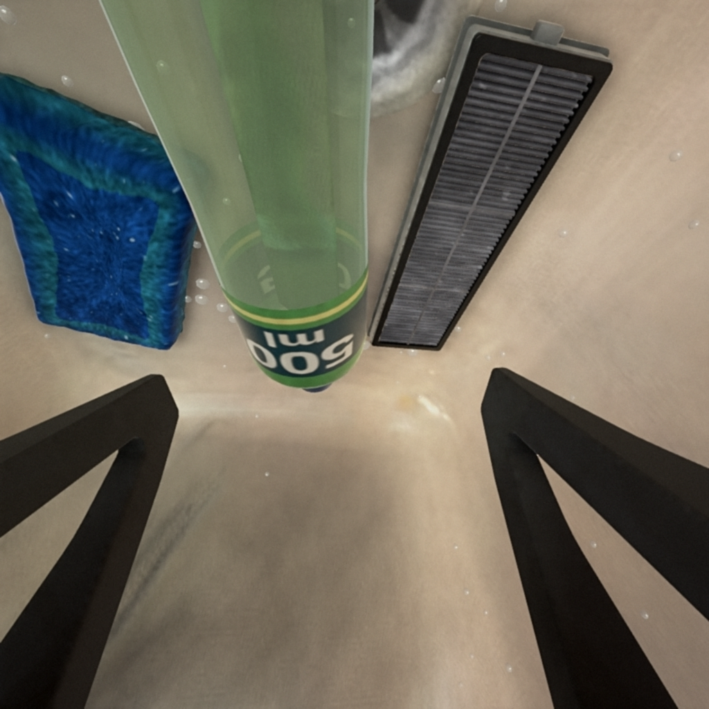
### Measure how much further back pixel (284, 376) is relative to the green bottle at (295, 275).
Along the depth axis, pixel (284, 376) lies beyond the green bottle at (295, 275) by 4.7 centimetres.

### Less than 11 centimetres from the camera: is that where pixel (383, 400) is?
Nope

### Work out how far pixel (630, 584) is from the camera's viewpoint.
Pixel (630, 584) sits 13.2 centimetres from the camera.

